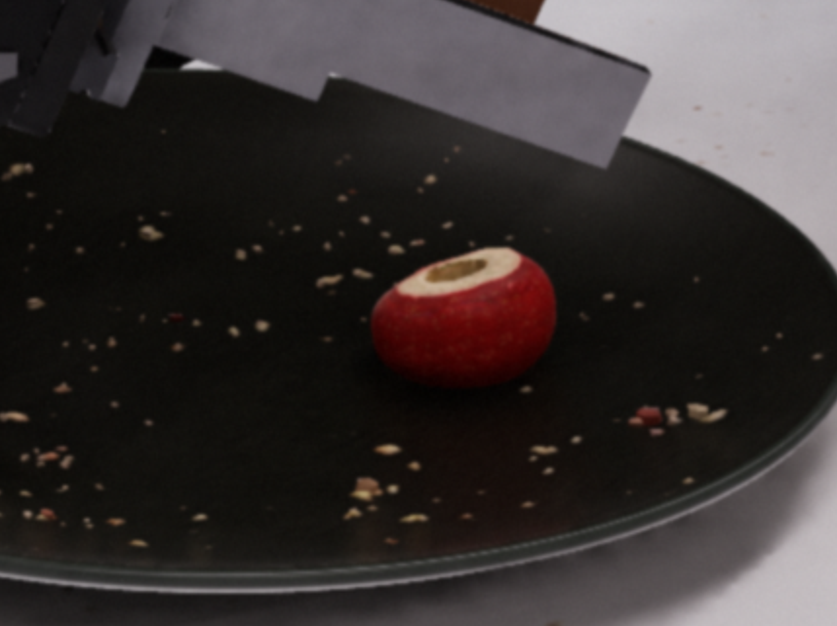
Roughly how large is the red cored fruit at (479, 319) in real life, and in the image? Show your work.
Physical span ≈ 2.9 cm
Edges: (376, 350), (553, 297)
Apparent span = √((553 - 376)² + (350 - 297)²) = 185 px
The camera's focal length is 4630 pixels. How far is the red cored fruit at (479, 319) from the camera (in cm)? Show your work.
Distance = focal length · physical span / apparent span = 4630 · 2.9 / 185 = 72.6 cm
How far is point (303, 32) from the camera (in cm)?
68.7
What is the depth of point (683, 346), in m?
0.746
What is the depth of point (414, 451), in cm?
72.4
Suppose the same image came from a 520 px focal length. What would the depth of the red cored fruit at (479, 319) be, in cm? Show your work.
Distance = focal length · physical span / apparent span = 520 · 2.9 / 185 = 8.2 cm
